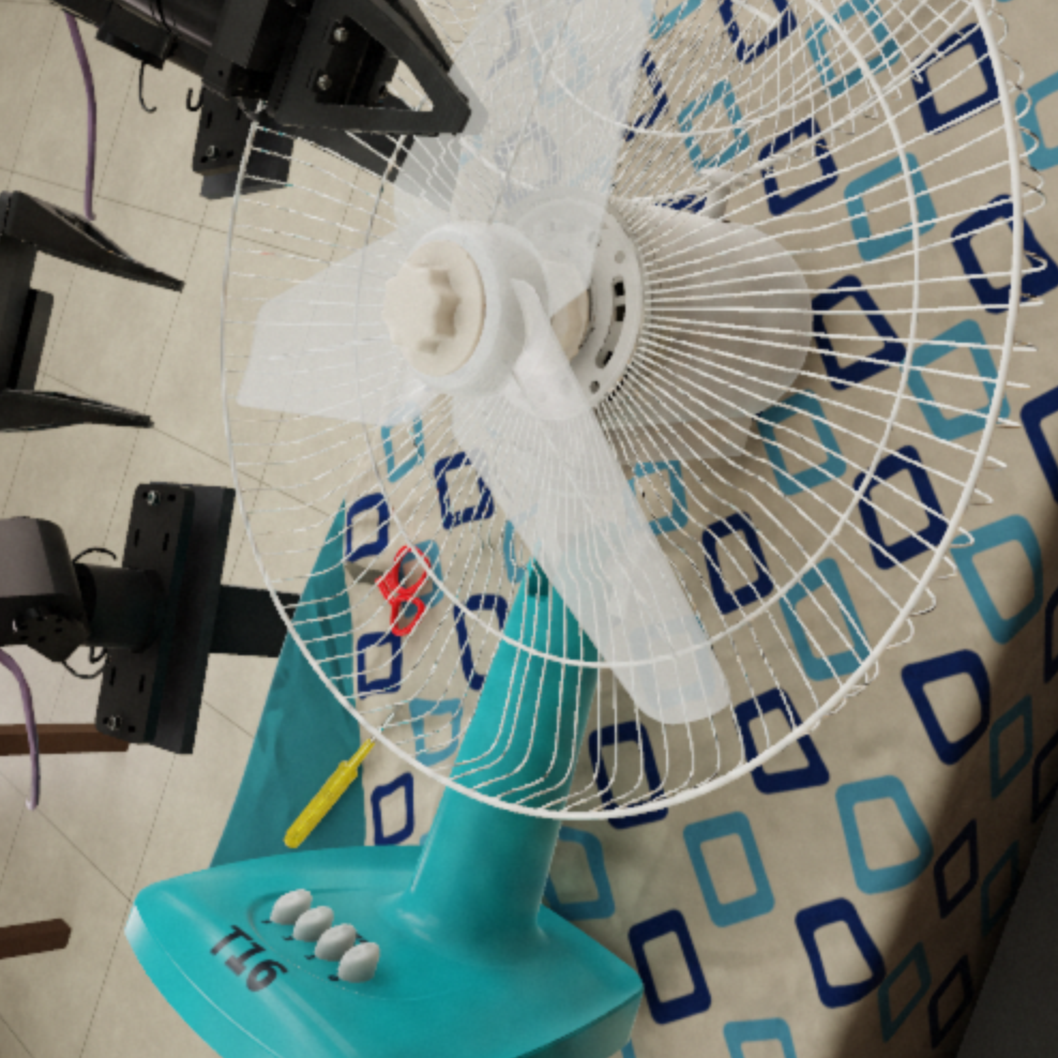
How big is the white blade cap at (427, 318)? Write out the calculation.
True span ≈ 4.6 cm
Opposite edges: (400, 346), (477, 269)
Span in the image = √((477 − 400)² + (346 − 269)²) = 109 px
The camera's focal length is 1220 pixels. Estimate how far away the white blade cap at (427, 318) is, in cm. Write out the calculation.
Depth = focal length × true span ÷ span in the image = 1220 × 4.6 ÷ 109 = 51.5 cm
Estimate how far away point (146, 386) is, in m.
2.40
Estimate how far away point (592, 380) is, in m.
0.55
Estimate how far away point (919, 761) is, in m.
0.58
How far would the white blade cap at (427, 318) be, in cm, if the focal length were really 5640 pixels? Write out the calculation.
Depth = focal length × true span ÷ span in the image = 5640 × 4.6 ÷ 109 = 238.0 cm
